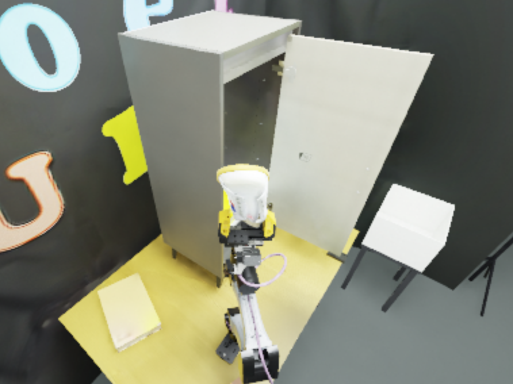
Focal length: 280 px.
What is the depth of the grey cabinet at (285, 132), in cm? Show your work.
Actual span ~ 78.2 cm
Edges: (146, 164), (410, 105)
Apparent span = sqrt((410 - 146)**2 + (164 - 105)**2) = 271 px
Depth = focal length * actual span / apparent span = 280 * 78.2 / 271 = 80.8 cm
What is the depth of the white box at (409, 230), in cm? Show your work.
Actual span ~ 42.3 cm
Edges: (396, 259), (426, 195)
Apparent span = sqrt((426 - 396)**2 + (259 - 195)**2) = 71 px
Depth = focal length * actual span / apparent span = 280 * 42.3 / 71 = 166.8 cm
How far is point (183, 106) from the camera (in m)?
0.714
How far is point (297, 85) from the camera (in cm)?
87.7
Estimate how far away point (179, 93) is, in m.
0.699
